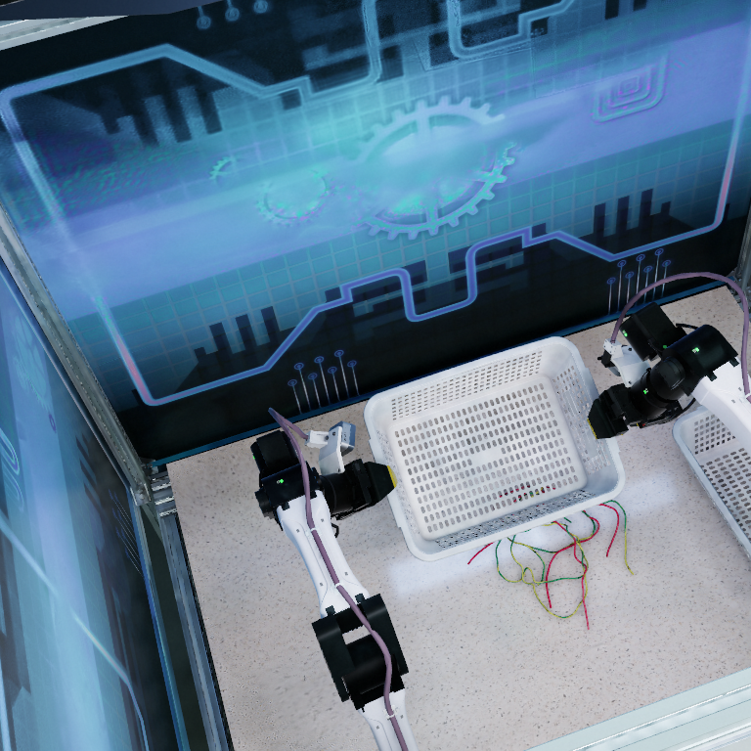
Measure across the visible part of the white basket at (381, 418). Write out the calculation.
Physical size ≈ 26.8 cm
Edge pixels: (466, 362), (522, 531)
Size in pixels = sqrt((522 - 466)^2 + (531 - 362)^2) = 178 px
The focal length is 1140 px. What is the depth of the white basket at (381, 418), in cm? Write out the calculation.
Distance from the camera = focal length * physical size / size in pixels = 1140 * 26.8 / 178 = 171.6 cm
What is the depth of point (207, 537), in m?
1.941
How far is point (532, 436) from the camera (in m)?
1.819
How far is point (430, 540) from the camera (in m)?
1.767
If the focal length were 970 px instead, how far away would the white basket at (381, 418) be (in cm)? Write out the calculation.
Distance from the camera = focal length * physical size / size in pixels = 970 * 26.8 / 178 = 146.0 cm
